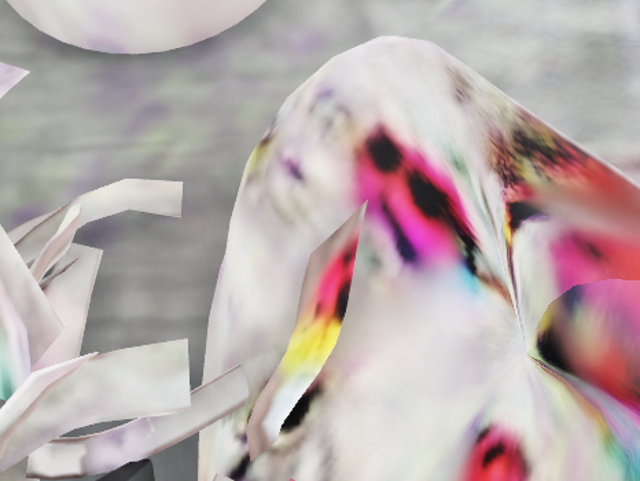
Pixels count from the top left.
(1) Depth-wise, which is further back, the point at (370, 421) or the point at (54, 351)?
Solution: the point at (54, 351)
(2) Tell me how far into the scene the point at (599, 304) sits, measured from the camera. (Unit: centimeters)
Solution: about 10.5 cm
(3) is the point at (331, 264) more distant from the lens than the point at (615, 432)
Solution: yes
(4) Give me the depth of the point at (291, 356). (Unit: centimeters)
Solution: about 11.5 cm
(5) What is the depth value of the point at (444, 448)? (Unit: centimeters)
Solution: about 11.5 cm
